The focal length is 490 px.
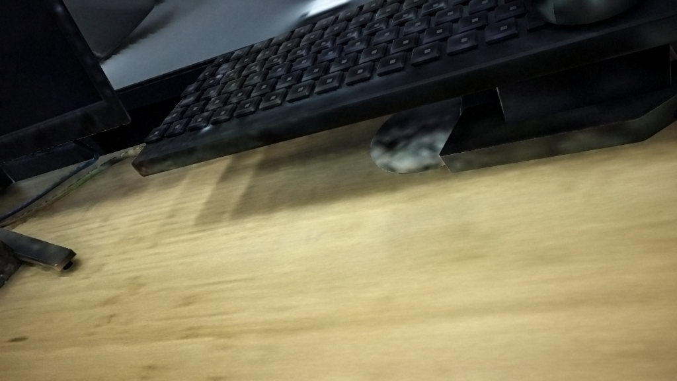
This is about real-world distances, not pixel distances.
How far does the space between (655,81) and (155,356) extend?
0.30m

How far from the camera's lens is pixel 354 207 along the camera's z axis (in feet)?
0.99

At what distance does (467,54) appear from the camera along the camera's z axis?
0.795ft

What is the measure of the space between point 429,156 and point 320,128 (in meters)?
0.07

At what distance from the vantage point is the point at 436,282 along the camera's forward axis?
23.4cm

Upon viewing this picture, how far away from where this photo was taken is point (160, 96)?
0.93 metres

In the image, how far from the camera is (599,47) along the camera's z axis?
21.1 centimetres

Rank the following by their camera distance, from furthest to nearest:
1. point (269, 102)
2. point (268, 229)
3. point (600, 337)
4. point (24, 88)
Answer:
point (24, 88)
point (268, 229)
point (269, 102)
point (600, 337)

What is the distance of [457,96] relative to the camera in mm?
242

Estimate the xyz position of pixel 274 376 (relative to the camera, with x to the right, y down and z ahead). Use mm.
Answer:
(-30, 88, 233)

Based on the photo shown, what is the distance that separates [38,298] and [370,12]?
0.33m

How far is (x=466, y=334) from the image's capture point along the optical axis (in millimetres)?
207

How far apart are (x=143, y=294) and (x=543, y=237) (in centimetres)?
25.1

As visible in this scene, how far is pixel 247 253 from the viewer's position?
314 mm

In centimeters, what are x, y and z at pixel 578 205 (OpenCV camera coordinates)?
(11.3, 0.7, 23.2)

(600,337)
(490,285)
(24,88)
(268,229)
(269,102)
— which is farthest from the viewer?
(24,88)

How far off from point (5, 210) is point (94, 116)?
0.895 ft

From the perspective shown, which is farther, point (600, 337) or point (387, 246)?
point (387, 246)

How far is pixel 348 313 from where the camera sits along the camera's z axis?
243 mm

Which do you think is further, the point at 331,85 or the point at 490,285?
the point at 331,85

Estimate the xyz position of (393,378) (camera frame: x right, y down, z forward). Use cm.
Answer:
(2.3, 7.8, 20.7)

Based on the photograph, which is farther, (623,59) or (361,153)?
(361,153)

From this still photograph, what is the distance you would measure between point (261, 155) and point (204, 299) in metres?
0.14
